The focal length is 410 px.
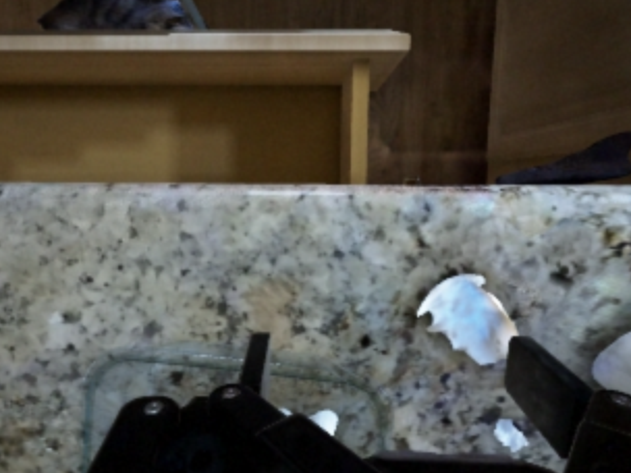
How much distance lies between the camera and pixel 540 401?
131 millimetres

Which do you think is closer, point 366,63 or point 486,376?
point 486,376

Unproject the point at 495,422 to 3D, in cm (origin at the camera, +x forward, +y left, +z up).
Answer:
(28.0, -11.9, -12.5)

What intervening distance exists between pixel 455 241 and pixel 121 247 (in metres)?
0.212

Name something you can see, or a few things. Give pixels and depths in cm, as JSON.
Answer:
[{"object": "white garlic skin", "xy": [476, 330], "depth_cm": 27.0}]

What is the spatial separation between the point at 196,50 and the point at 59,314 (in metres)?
0.210

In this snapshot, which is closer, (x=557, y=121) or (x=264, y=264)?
(x=264, y=264)

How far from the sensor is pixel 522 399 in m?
0.143

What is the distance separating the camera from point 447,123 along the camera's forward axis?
115.6 centimetres

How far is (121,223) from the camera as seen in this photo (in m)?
0.253

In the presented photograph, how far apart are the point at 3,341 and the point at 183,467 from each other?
238 mm

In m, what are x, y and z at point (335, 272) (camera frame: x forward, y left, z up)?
(0.263, -0.012, -0.023)

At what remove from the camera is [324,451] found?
0.079 metres

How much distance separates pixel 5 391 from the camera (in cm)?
26.4

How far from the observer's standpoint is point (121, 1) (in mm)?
342

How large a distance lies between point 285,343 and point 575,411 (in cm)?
17.9

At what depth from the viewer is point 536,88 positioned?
33.48 inches

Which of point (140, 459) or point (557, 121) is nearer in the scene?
point (140, 459)
